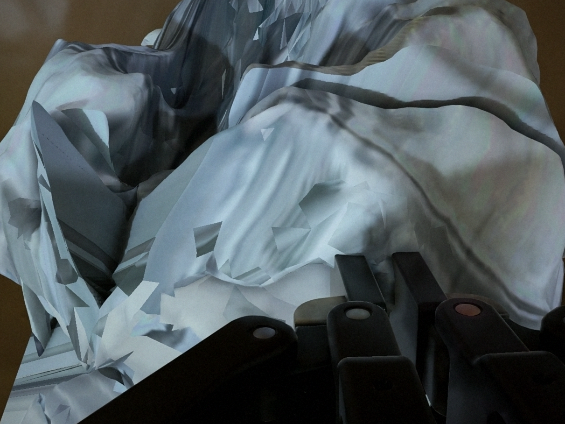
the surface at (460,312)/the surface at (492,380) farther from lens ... The surface at (460,312)
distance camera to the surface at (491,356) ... 103 millimetres
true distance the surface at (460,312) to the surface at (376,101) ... 78 millimetres
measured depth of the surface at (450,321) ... 121 millimetres
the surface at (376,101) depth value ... 184 millimetres
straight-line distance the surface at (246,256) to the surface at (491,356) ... 79 millimetres
